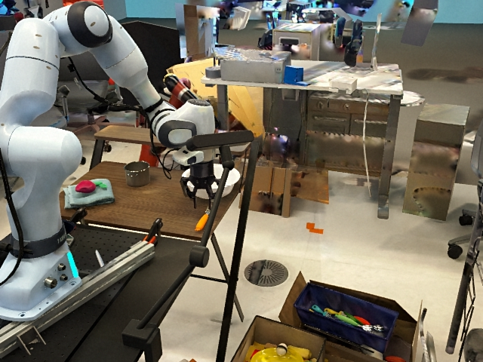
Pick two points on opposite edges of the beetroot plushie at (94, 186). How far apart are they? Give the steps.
Physical size: about 10.9 cm
Edges: (75, 186), (106, 186)
Size in pixels = 106 - 75 = 31 px
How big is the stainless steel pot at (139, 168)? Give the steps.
Physical size: about 8.9 cm
Edges: (125, 174), (149, 173)
Size in pixels = sqrt((149 - 125)^2 + (174 - 173)^2) = 24 px
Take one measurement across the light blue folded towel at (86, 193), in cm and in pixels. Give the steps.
Physical size: about 16.7 cm
Edges: (64, 196), (112, 190)
Size in pixels = sqrt((112 - 64)^2 + (196 - 190)^2) = 48 px
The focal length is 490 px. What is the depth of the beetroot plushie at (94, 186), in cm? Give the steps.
Depth = focal length * physical size / size in pixels = 490 * 10.9 / 31 = 172.3 cm
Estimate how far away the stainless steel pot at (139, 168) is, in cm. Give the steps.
Depth = focal length * physical size / size in pixels = 490 * 8.9 / 24 = 181.7 cm
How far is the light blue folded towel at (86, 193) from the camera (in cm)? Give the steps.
Depth = focal length * physical size / size in pixels = 490 * 16.7 / 48 = 170.5 cm
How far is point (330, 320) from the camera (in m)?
1.87
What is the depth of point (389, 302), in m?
1.91
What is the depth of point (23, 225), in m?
1.08
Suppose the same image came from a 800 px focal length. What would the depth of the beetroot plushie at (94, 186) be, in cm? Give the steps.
Depth = focal length * physical size / size in pixels = 800 * 10.9 / 31 = 281.3 cm
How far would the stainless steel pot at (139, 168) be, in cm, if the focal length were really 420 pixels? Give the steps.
Depth = focal length * physical size / size in pixels = 420 * 8.9 / 24 = 155.8 cm
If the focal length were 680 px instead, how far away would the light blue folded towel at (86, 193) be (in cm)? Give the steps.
Depth = focal length * physical size / size in pixels = 680 * 16.7 / 48 = 236.6 cm
